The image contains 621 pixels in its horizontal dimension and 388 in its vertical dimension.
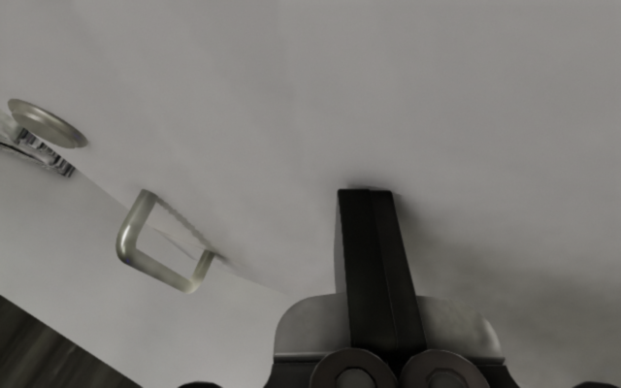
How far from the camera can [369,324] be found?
0.06 meters

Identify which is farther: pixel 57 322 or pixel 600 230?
pixel 57 322

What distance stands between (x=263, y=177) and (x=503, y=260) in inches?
2.48

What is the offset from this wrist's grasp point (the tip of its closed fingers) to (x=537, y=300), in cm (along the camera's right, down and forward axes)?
(5.3, 2.4, 2.3)

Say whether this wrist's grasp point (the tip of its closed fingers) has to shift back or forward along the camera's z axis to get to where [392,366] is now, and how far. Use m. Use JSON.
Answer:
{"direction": "back", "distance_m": 0.035}

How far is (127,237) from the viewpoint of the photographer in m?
0.16

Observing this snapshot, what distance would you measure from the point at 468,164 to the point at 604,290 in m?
0.06

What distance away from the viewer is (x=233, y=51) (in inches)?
2.47

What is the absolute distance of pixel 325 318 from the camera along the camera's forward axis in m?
0.07

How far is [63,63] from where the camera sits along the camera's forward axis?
0.09 meters

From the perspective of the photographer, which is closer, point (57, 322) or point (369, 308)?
point (369, 308)

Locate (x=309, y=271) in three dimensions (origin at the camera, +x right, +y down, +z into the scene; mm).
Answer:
(-1, 38, 204)

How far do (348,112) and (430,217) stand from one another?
0.125ft

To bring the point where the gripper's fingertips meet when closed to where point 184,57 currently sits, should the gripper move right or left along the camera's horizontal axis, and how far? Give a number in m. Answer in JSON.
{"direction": "left", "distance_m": 0.033}

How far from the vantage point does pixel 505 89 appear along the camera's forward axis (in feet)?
0.16

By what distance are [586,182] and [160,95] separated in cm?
7.8

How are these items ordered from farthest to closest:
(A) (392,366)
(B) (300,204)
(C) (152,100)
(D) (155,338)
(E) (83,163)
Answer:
(D) (155,338) → (E) (83,163) → (B) (300,204) → (C) (152,100) → (A) (392,366)

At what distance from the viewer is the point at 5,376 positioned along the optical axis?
5.096 ft

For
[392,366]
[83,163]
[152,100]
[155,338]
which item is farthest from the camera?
[155,338]

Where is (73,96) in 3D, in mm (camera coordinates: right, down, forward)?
(-60, -25, 104)

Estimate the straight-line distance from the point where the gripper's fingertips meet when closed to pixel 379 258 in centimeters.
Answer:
2.4

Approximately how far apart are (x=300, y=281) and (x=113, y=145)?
0.14 m

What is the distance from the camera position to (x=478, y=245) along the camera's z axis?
9.7 cm

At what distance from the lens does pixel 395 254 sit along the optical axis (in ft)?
0.24

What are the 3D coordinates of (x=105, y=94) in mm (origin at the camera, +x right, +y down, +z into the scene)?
(-48, -23, 95)

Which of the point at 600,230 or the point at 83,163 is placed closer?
the point at 600,230

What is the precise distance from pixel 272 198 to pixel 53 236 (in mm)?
908
